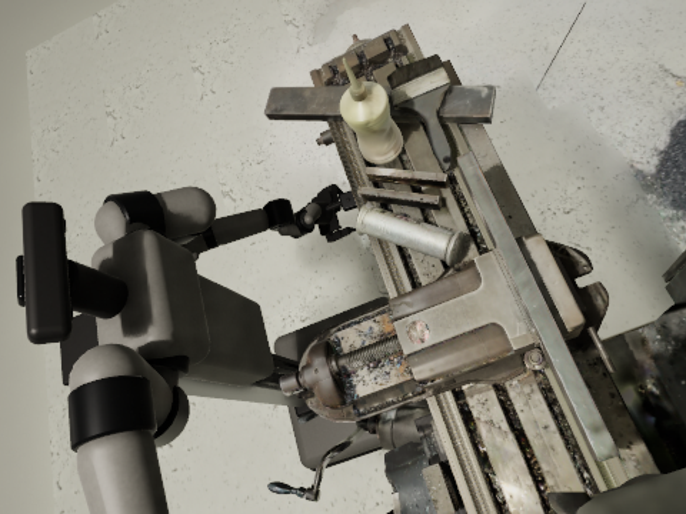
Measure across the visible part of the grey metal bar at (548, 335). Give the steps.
True size ≈ 45.0 cm
Edge pixels: (463, 154), (607, 459)
Apparent size = √((607 - 463)² + (459 - 154)²) = 337 px
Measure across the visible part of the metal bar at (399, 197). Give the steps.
True size ≈ 15.2 cm
Edge pixels: (357, 192), (441, 203)
Apparent size = √((441 - 357)² + (203 - 192)²) = 85 px
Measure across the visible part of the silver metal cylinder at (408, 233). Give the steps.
True size ≈ 18.3 cm
Edge pixels: (357, 217), (461, 250)
Apparent size = √((461 - 357)² + (250 - 217)²) = 109 px
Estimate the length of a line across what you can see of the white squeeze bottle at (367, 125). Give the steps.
True size ≈ 6.6 cm
Edge pixels: (354, 132), (390, 114)
Apparent size = √((390 - 354)² + (132 - 114)²) = 40 px
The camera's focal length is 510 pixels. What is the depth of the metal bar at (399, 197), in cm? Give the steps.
Distance from the camera = focal length × true size / apparent size = 510 × 15.2 / 85 = 91.2 cm
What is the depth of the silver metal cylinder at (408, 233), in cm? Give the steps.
Distance from the camera = focal length × true size / apparent size = 510 × 18.3 / 109 = 85.6 cm
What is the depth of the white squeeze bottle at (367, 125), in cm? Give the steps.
Distance from the camera = focal length × true size / apparent size = 510 × 6.6 / 40 = 84.2 cm
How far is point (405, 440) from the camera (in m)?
1.027
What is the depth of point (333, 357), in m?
0.778
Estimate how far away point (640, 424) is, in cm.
80.3
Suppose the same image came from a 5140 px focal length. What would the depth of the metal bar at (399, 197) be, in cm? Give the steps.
Distance from the camera = focal length × true size / apparent size = 5140 × 15.2 / 85 = 919.2 cm
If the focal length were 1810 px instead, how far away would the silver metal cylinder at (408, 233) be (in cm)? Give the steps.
Distance from the camera = focal length × true size / apparent size = 1810 × 18.3 / 109 = 303.9 cm
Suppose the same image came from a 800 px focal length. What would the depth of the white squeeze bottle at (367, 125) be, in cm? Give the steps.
Distance from the camera = focal length × true size / apparent size = 800 × 6.6 / 40 = 132.0 cm
